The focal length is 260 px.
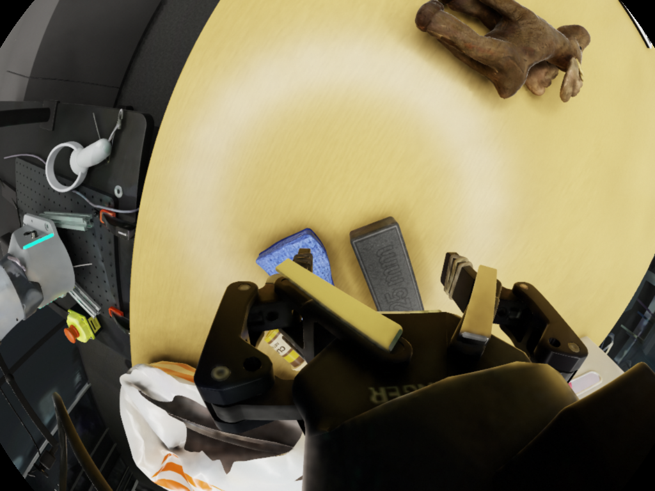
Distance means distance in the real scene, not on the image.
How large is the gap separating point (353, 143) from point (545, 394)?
0.247 m

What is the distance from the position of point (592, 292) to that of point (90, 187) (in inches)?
36.63

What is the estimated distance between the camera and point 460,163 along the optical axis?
0.243 metres

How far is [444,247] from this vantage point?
277 millimetres

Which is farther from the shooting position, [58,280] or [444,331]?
[58,280]

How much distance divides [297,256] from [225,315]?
0.060 m

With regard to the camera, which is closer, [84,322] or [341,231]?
[341,231]

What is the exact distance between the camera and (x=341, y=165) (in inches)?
9.85

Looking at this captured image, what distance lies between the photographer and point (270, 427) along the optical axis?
16.48 inches

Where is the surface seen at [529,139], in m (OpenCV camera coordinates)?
(0.234, -0.123, 0.225)

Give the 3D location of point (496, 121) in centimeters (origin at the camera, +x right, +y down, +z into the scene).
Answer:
(18.2, -13.4, 22.2)

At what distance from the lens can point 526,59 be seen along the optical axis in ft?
0.492

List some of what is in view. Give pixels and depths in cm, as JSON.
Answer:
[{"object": "controller", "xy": [81, 162], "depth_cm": 29.3}, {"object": "brown plush toy", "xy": [520, 40], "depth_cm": 14.2}, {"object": "emergency stop button", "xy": [81, 327], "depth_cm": 40.4}, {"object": "dark gray block", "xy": [386, 246], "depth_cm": 24.9}]

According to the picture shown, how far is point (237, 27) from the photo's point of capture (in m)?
0.196

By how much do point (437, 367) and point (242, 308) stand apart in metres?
0.071

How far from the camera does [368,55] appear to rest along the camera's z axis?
208 millimetres

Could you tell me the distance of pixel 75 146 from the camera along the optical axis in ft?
0.946

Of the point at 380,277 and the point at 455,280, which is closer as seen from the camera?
the point at 455,280
